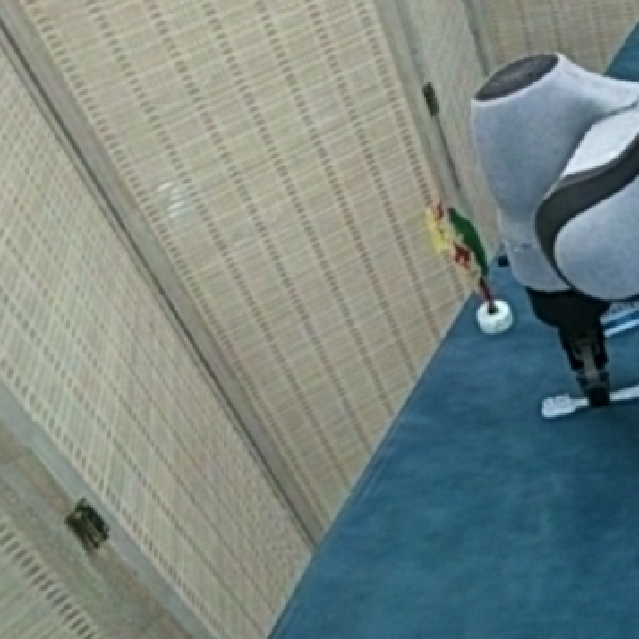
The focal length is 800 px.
closer to viewer point (124, 65) vs the colourful ornament seen at (489, 319):
the colourful ornament seen at (489, 319)
closer to viewer point (351, 131) vs point (95, 317):
point (95, 317)
closer to viewer point (24, 9) vs point (31, 258):
point (31, 258)
point-to-point distance point (95, 317)–the colourful ornament seen at (489, 319):
44.9 cm
estimated depth of point (280, 545):
137.3 cm
point-to-point distance point (280, 545)–point (31, 258):
70.3 cm
point (351, 131) distance from point (124, 65):
33.7 cm
point (24, 9) to point (358, 425) straight line:
86.7 cm
